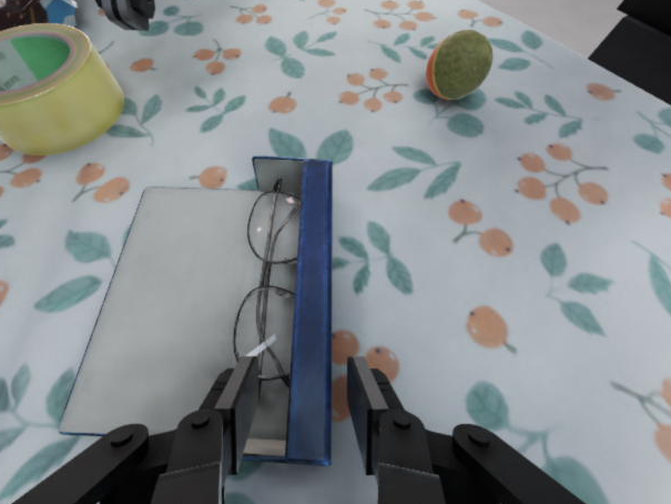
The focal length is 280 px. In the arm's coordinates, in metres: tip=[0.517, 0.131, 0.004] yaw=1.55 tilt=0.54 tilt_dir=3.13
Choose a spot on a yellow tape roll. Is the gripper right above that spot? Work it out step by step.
Yellow tape roll: at (74, 99)
Spot straight below the gripper: (302, 383)
Offset right in the image ≈ -0.175 m
Offset up in the image ≈ 0.193 m
Image right, in the arm's axes = (cos(yaw), sin(yaw)) = (cos(1.55), sin(1.55)) = (0.021, 1.000)
Image up, in the arm's axes = (-sin(yaw), cos(yaw)) = (-1.000, 0.021)
Move = offset right · image right + offset up · image up = -0.175 · (0.021, 1.000) + 0.193 · (-1.000, 0.021) = (-0.197, -0.171) m
Goal = tip + move = (0.517, 0.131) + (-0.197, -0.171) = (0.320, -0.040) m
Length of the move = √((-0.197)² + (-0.171)²) = 0.261 m
Lined up (within 0.02 m)? 0.261 ≥ 0.02, so no
